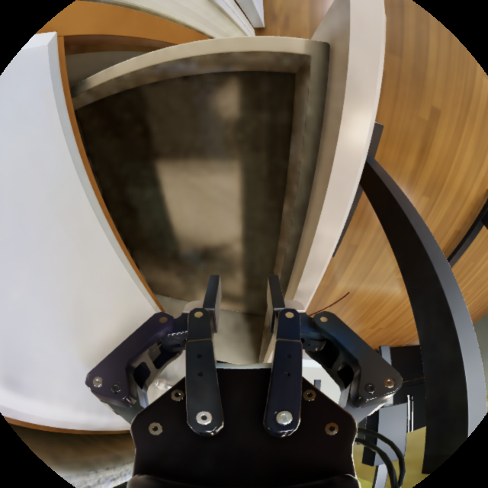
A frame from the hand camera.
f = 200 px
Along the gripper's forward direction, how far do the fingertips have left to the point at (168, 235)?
29.0cm.
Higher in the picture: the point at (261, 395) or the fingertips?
The fingertips.
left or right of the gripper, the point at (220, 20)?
Left.
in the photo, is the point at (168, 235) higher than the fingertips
Yes.
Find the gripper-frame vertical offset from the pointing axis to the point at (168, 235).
Down: 7.4cm.
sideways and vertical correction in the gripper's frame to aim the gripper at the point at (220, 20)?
Left: 3.9cm / up: 35.0cm.
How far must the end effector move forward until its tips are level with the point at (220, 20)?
20.4cm.
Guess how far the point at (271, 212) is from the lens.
35.0cm.
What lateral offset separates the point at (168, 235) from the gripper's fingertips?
Left: 17.2cm.
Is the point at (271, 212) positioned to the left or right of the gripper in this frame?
Right.
